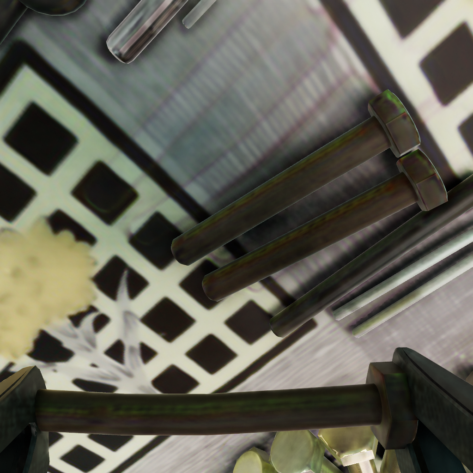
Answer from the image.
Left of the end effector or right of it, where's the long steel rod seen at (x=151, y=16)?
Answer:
Easy: left.
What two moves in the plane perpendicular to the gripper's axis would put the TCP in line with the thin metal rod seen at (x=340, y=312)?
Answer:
Go 4.1 cm right and 1.1 cm down.
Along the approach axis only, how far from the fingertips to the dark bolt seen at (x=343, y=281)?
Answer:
It's 3.4 cm.
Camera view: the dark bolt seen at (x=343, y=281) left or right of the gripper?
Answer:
The dark bolt seen at (x=343, y=281)? right.
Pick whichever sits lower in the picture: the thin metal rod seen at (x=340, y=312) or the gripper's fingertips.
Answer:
The gripper's fingertips are lower in the picture.
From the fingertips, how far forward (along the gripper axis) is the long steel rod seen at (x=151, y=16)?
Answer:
3.1 cm along the approach axis.
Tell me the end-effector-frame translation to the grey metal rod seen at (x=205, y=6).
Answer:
The gripper should go 0.1 cm left, 7.8 cm up and 3.5 cm forward.
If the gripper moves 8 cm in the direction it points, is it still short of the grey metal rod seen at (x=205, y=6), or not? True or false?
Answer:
false
